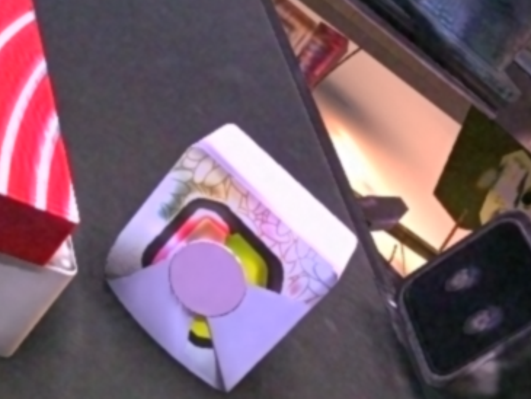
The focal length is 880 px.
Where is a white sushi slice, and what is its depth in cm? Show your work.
Pixel: (227, 251)
Edge pixels: (151, 336), (295, 179)
Span in the image = sqrt((295 - 151)^2 + (336 - 179)^2) = 213 px
Real span: about 4.3 cm
Distance = focal length * real span / span in the image = 880 * 4.3 / 213 = 17.8 cm
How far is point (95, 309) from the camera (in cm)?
17.6
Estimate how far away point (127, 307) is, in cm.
18.1
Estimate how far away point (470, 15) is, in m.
0.68
